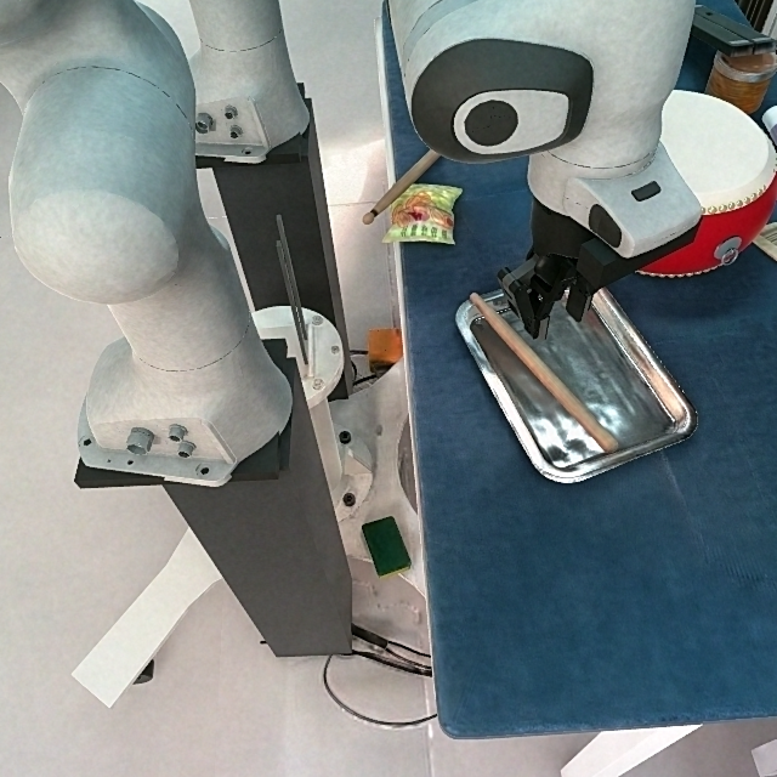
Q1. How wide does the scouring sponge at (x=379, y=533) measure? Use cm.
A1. 6.2 centimetres.

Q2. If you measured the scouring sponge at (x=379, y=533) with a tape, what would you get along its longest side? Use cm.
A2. 10.6 centimetres.

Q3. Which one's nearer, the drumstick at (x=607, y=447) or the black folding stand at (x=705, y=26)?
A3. The drumstick.

